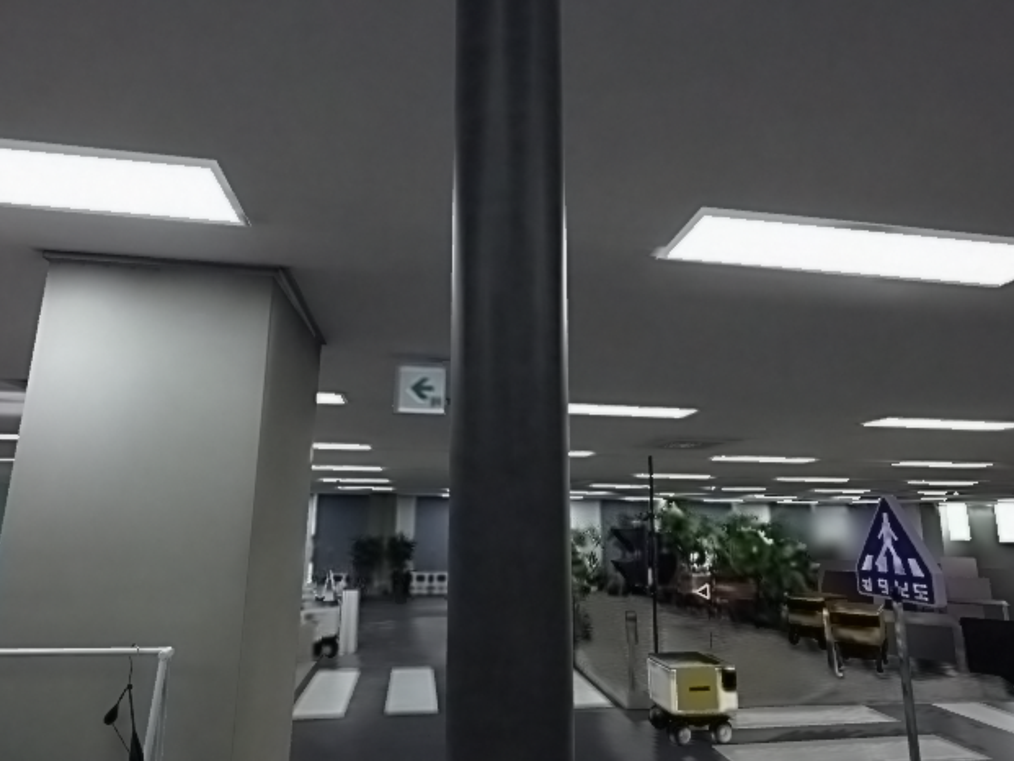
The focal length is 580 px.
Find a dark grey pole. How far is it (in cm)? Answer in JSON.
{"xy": [500, 668], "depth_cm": 7.4}
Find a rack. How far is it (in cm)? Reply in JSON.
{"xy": [136, 760], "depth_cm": 124.1}
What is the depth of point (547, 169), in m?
0.088
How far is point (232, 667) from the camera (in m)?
1.644
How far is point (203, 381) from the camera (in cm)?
178.1
